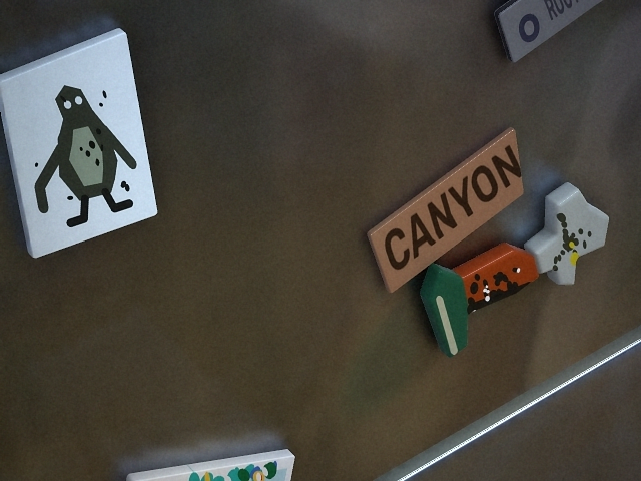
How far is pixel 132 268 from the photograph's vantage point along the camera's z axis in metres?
0.713

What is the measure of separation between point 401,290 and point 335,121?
116 mm

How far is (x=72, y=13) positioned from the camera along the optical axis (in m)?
0.630

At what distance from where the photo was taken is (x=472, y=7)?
0.756 m

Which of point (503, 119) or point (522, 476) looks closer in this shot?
point (503, 119)

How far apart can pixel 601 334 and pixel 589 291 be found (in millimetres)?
39

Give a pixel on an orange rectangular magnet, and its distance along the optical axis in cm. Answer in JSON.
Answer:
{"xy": [458, 216], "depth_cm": 81.7}

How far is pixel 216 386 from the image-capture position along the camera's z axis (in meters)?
0.782

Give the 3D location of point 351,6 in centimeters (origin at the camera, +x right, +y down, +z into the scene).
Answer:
(1.2, -9.3, 71.2)

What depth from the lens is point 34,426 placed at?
2.381 feet

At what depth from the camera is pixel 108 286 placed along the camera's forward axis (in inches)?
27.96

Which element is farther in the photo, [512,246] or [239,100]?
[512,246]

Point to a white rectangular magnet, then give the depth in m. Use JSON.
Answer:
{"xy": [78, 96], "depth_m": 0.644}

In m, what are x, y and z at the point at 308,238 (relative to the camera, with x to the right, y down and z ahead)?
(-0.005, -0.001, 0.768)

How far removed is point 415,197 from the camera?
795 millimetres

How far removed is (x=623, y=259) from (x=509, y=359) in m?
0.082

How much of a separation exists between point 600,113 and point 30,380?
0.308 m

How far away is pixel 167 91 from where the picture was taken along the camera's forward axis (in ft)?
2.218

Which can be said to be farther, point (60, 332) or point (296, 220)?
point (296, 220)
